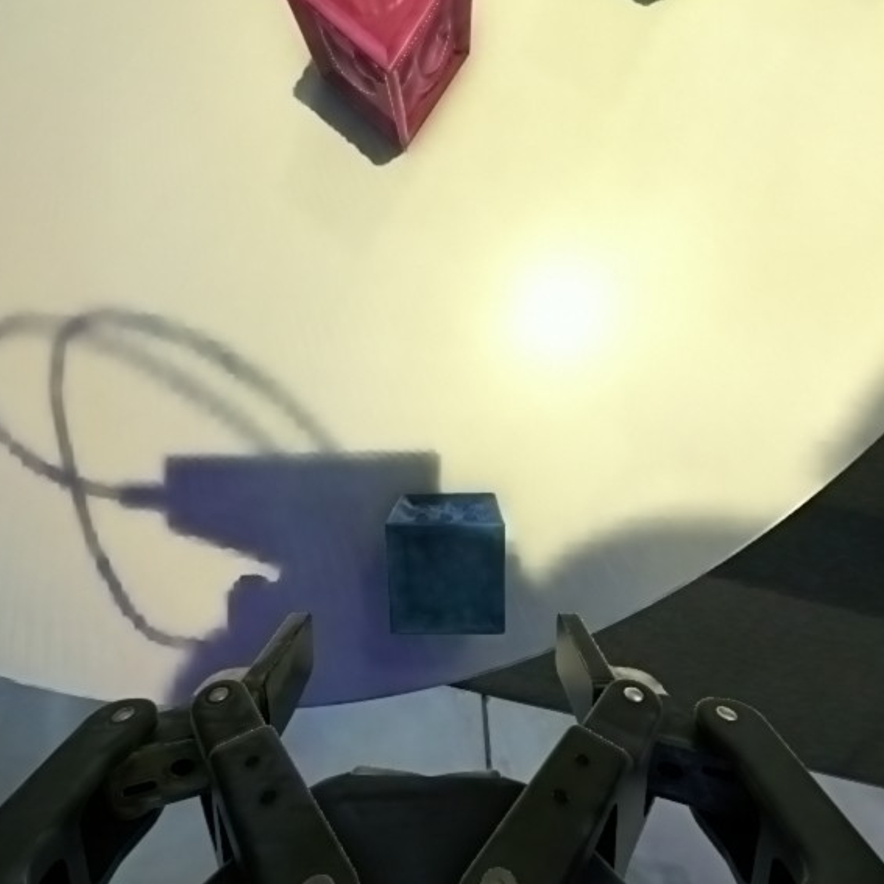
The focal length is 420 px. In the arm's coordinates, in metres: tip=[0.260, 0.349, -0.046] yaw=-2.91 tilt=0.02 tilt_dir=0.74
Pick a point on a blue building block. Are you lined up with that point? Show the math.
Blue building block: at (459, 560)
Where the gripper would land: (440, 577)
Offset right in the picture ≈ 0.008 m
Offset up in the picture ≈ 0.008 m
Picture right, in the arm's axes = (cos(yaw), sin(yaw)) = (cos(-2.91), sin(-2.91)) = (-0.973, -0.230)
Picture up, in the arm's axes = (-sin(yaw), cos(yaw)) = (0.230, -0.973)
Move = offset right × picture right + offset up × picture up = 0.008 × (-0.973, -0.230) + 0.008 × (0.230, -0.973) = (-0.006, -0.010) m
New position = tip + move = (0.260, 0.349) + (-0.006, -0.010) = (0.254, 0.339) m
Distance to move = √((-0.006)² + (-0.010)²) = 0.012 m
Lined up (within 0.02 m)? 0.012 < 0.02, so yes
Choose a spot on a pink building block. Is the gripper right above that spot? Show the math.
Pink building block: at (354, 7)
Where the gripper would land: (440, 577)
Offset right in the picture ≈ -0.031 m
Offset up in the picture ≈ 0.226 m
Picture right, in the arm's axes = (cos(yaw), sin(yaw)) = (cos(-2.91), sin(-2.91)) = (-0.973, -0.230)
Picture up, in the arm's axes = (-sin(yaw), cos(yaw)) = (0.230, -0.973)
Move = offset right × picture right + offset up × picture up = -0.031 × (-0.973, -0.230) + 0.226 × (0.230, -0.973) = (0.082, -0.213) m
New position = tip + move = (0.260, 0.349) + (0.082, -0.213) = (0.342, 0.136) m
Distance to move = √(0.082² + (-0.213)²) = 0.228 m
Lined up (within 0.02 m)? 0.228 ≥ 0.02, so no
